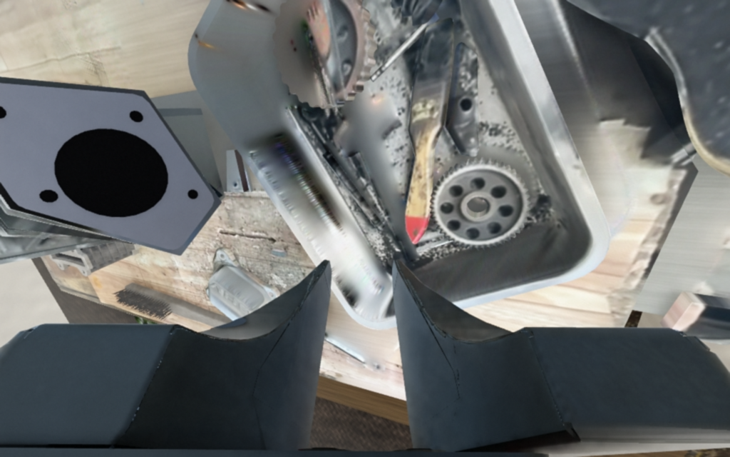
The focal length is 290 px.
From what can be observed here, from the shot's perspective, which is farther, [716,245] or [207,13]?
[716,245]

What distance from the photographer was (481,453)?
0.025m

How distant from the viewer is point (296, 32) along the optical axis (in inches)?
8.64

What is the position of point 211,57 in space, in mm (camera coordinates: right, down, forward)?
(-123, -136, 231)

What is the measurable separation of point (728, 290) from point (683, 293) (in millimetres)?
38

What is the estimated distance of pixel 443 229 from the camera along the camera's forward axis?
9.36 inches

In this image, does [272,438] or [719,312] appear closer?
[272,438]

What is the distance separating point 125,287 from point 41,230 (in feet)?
1.258

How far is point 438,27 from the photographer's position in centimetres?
19.0

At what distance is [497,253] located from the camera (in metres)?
0.232

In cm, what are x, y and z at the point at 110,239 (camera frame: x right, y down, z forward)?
(-18.1, 0.8, 20.6)

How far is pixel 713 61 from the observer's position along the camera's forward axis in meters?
0.145

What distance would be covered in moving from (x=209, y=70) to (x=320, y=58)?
0.306ft

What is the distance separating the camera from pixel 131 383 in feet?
0.097

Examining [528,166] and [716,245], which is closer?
[528,166]

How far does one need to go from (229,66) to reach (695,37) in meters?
0.301

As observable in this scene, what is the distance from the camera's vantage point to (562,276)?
18.6 cm
